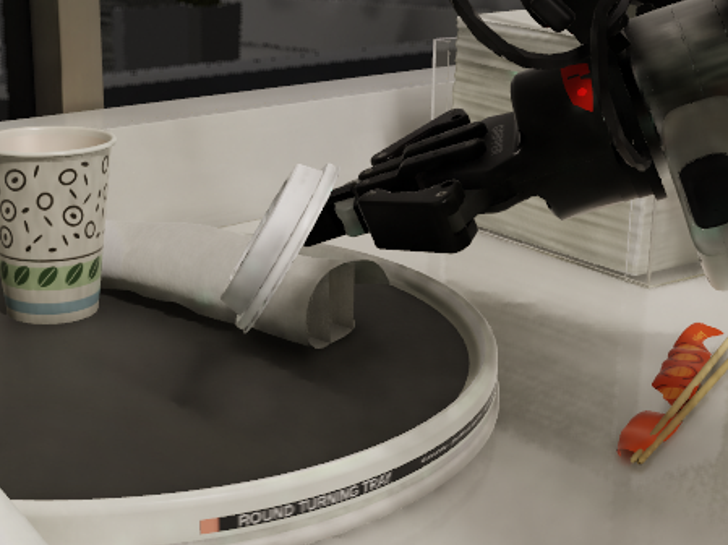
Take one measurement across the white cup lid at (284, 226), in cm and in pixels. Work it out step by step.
Physical size: about 7.7 cm
Endpoints: (236, 312), (317, 170)
Apparent size = sqrt((317 - 236)^2 + (312 - 170)^2) = 163 px
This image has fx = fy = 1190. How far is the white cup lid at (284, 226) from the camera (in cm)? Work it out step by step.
Depth = focal length * physical size / apparent size = 1190 * 7.7 / 163 = 56.2 cm
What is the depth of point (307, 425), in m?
0.60
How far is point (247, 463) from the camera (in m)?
0.56
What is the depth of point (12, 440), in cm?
58.8
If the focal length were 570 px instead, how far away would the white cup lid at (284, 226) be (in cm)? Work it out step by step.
Depth = focal length * physical size / apparent size = 570 * 7.7 / 163 = 26.9 cm
